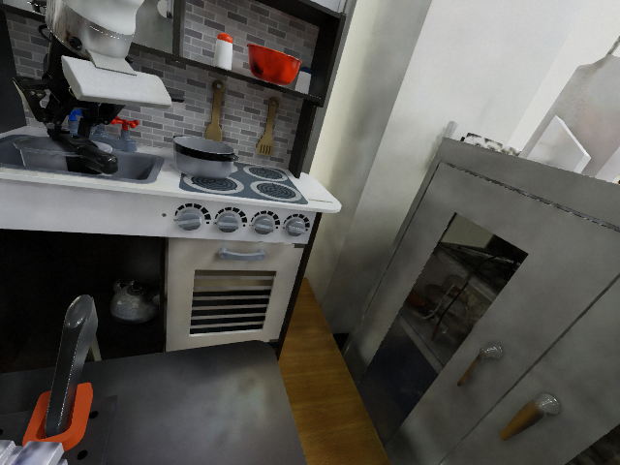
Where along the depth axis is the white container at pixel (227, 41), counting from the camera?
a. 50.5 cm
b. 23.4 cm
a
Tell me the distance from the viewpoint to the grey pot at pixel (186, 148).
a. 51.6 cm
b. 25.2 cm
a
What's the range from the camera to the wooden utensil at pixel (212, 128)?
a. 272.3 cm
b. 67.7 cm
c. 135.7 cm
b
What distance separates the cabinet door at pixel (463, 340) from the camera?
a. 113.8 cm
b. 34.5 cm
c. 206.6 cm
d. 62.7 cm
d
